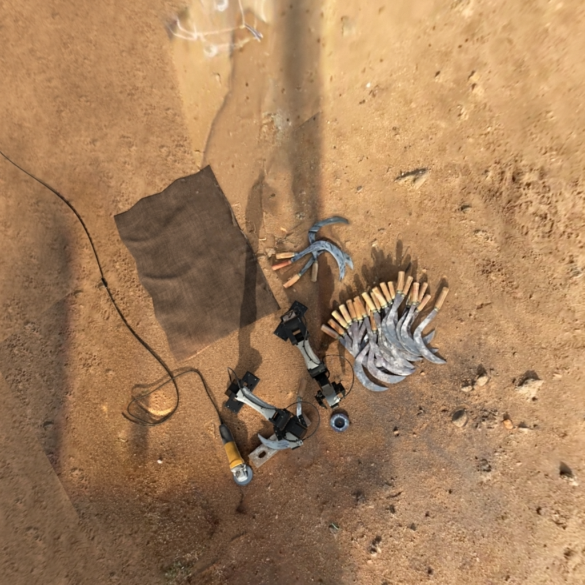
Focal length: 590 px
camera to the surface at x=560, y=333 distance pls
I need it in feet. 9.6 feet
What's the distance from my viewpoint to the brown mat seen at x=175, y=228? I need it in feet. 10.9 feet
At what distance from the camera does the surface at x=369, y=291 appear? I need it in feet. 10.0 feet
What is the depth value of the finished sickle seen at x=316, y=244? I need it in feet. 10.4 feet
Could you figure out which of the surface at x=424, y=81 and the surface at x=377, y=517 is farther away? The surface at x=424, y=81
